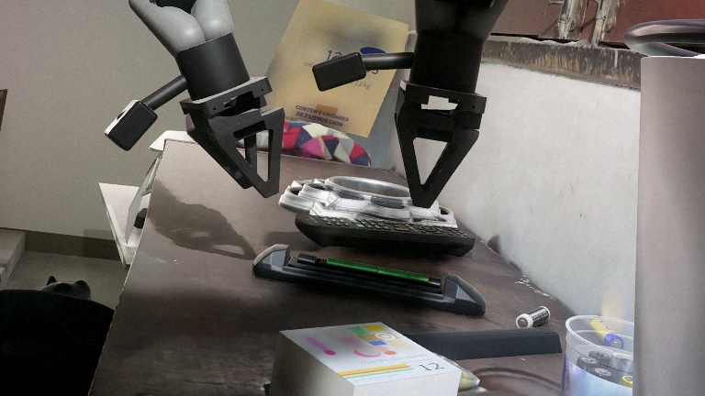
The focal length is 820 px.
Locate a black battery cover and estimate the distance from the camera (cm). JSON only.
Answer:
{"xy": [529, 342], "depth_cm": 68.4}

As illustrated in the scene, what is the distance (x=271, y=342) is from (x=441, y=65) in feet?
0.846

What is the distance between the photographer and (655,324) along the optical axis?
8.14 inches

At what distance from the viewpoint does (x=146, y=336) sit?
0.580 metres

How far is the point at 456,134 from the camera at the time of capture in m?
0.664

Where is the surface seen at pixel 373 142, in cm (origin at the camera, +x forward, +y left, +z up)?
(178.6, -4.5, 12.1)

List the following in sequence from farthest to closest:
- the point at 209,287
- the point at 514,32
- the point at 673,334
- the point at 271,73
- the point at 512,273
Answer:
the point at 271,73
the point at 514,32
the point at 512,273
the point at 209,287
the point at 673,334

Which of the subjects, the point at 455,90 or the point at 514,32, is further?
the point at 514,32

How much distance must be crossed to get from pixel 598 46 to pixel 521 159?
0.189m

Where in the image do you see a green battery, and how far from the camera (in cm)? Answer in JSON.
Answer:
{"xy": [340, 261], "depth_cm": 77.2}

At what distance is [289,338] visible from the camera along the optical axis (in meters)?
0.502

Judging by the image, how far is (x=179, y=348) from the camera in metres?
0.569

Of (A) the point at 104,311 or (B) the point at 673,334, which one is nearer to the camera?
(B) the point at 673,334

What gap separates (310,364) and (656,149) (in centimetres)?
31.6

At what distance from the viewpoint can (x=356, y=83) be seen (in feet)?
5.226

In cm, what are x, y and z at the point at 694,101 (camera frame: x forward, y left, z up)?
(18.1, -7.5, 2.1)

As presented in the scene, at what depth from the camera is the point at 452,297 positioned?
2.466ft

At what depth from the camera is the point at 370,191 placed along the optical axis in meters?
1.185

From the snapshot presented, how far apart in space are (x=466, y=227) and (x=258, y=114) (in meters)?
0.520
